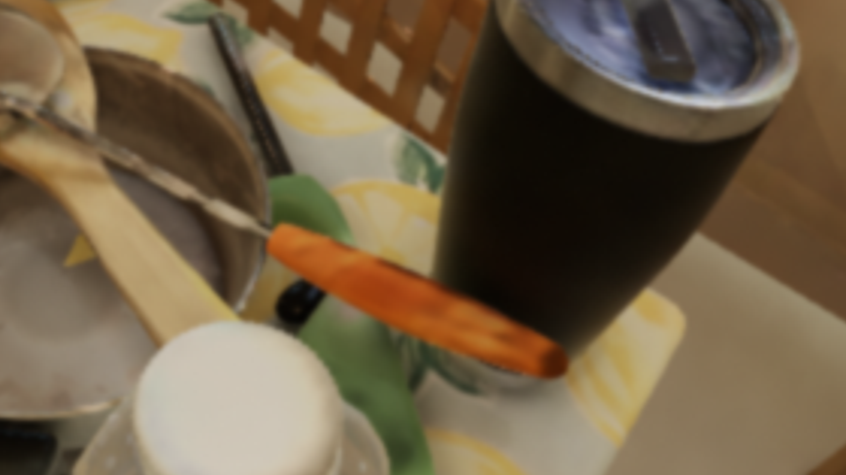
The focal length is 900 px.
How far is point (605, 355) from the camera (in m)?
0.36
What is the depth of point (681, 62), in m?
0.23
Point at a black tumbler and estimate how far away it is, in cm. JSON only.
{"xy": [614, 131], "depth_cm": 22.3}
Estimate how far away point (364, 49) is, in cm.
69.1
